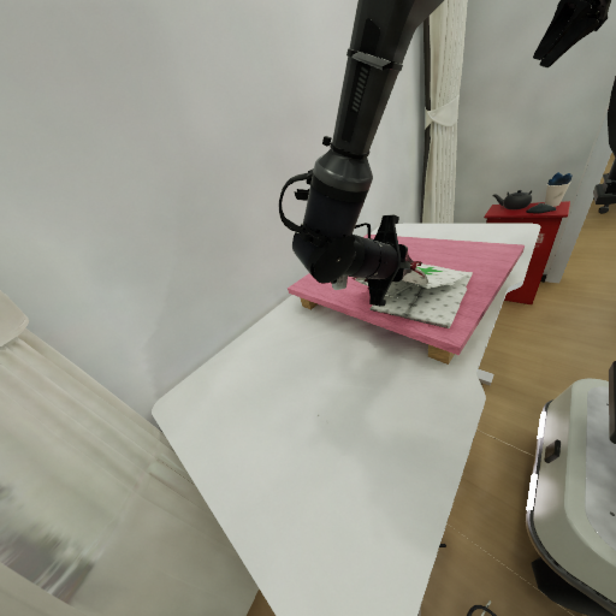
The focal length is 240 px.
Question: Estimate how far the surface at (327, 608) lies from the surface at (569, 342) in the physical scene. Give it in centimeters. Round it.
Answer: 168 cm

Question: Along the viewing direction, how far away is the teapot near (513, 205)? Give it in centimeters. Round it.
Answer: 135 cm

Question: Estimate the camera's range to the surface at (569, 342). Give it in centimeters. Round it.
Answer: 126 cm

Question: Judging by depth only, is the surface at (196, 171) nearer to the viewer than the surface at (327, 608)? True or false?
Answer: false

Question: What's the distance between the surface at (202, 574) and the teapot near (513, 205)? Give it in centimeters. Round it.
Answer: 202 cm

